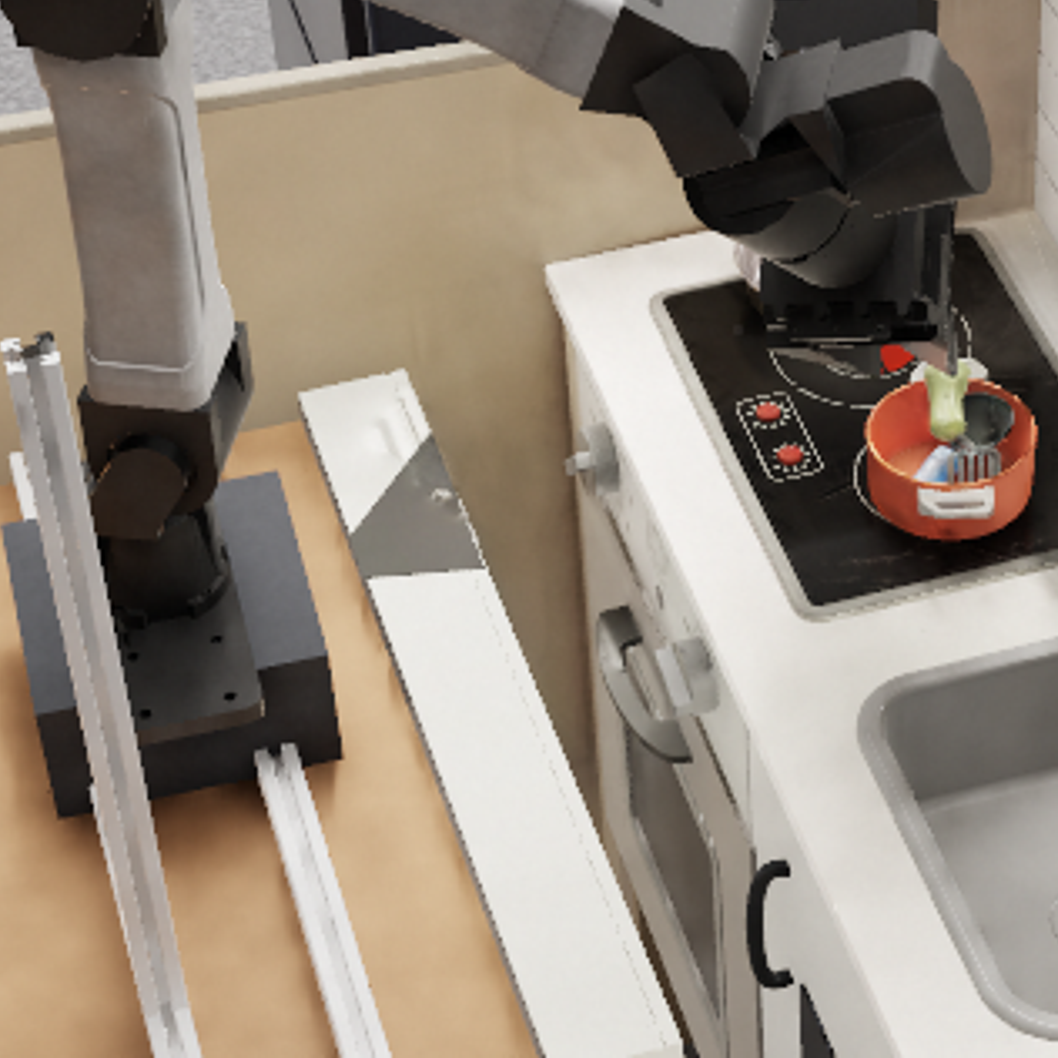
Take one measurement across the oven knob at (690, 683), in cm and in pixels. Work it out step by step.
Actual size ~ 3.7 cm
Endpoints: (676, 641), (700, 713)
Apparent size = sqrt((700 - 676)**2 + (713 - 641)**2) = 76 px
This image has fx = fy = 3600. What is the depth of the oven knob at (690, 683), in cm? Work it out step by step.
Depth = focal length * actual size / apparent size = 3600 * 3.7 / 76 = 175.3 cm
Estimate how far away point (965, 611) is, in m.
1.733
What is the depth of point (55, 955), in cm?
167.4
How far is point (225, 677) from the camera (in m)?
1.698
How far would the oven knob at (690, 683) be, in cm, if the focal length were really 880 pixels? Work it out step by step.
Depth = focal length * actual size / apparent size = 880 * 3.7 / 76 = 42.8 cm
